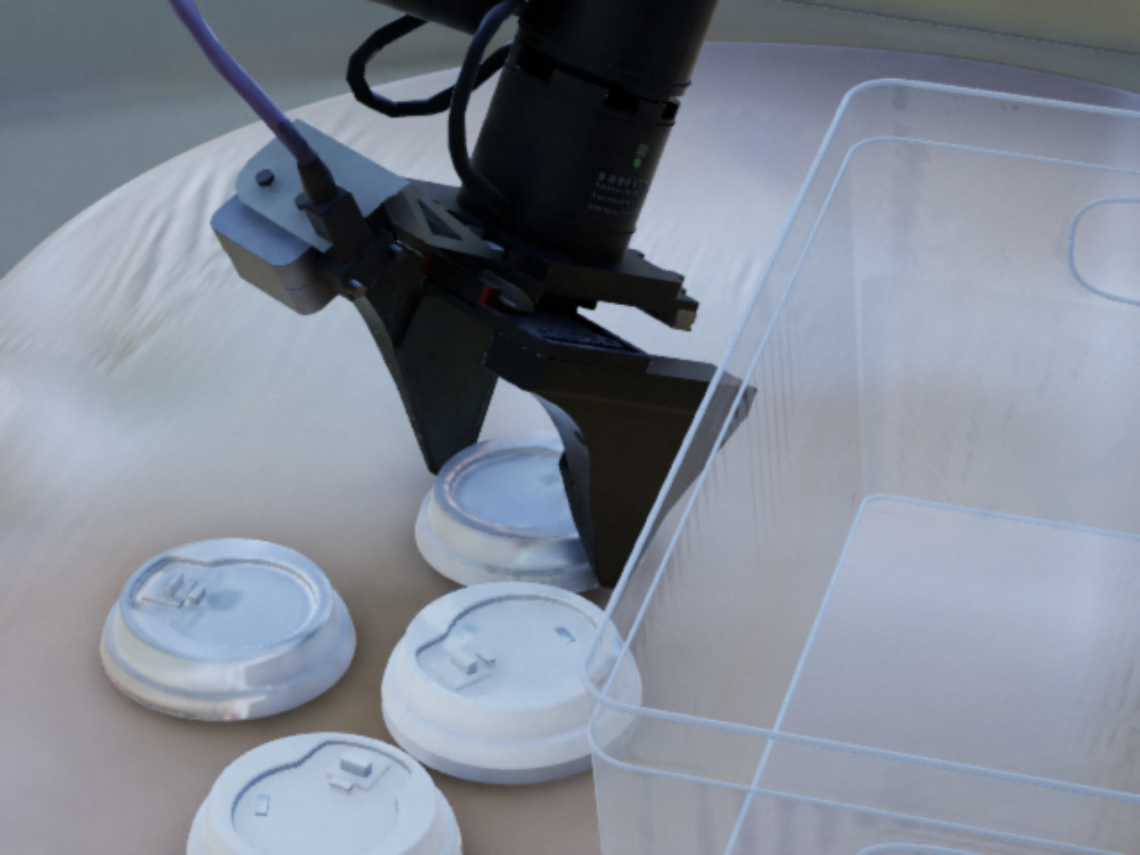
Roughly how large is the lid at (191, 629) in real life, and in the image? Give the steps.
True size: about 8.0 cm
Edges: (103, 629), (354, 629)
Size in pixels = 354 - 103 = 251 px
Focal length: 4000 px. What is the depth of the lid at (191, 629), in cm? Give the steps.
Depth = focal length * true size / size in pixels = 4000 * 8.0 / 251 = 127.5 cm
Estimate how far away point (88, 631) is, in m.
1.287
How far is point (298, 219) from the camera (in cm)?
120.6
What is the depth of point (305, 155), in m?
1.175
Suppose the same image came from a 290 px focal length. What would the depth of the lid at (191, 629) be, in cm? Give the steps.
Depth = focal length * true size / size in pixels = 290 * 8.0 / 251 = 9.2 cm
